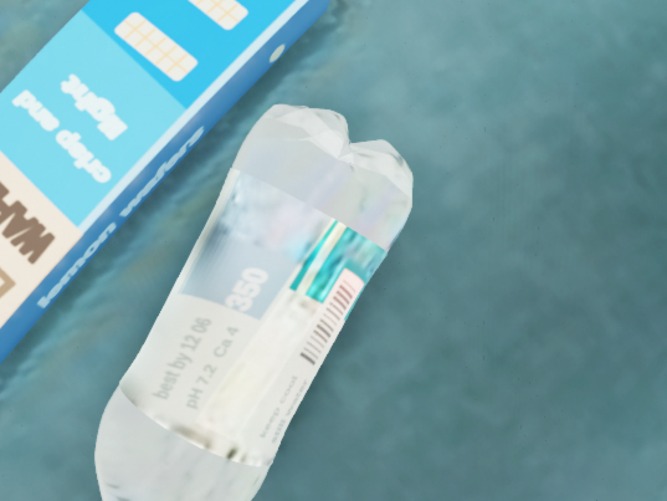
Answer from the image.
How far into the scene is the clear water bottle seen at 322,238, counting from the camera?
24 cm.

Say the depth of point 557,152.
31 cm.

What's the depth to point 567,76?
31 cm.

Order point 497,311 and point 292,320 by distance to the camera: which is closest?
Point 292,320.

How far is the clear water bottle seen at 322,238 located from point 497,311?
9 cm.

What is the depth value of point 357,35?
30 cm.

